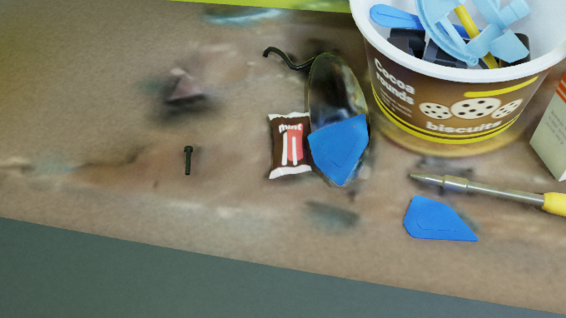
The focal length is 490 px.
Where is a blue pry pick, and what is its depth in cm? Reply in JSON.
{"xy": [435, 222], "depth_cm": 23.5}
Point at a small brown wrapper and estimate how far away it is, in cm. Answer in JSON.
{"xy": [295, 141], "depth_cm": 26.5}
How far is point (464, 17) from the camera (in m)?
0.270
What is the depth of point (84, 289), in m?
0.233
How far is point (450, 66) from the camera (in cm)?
26.9
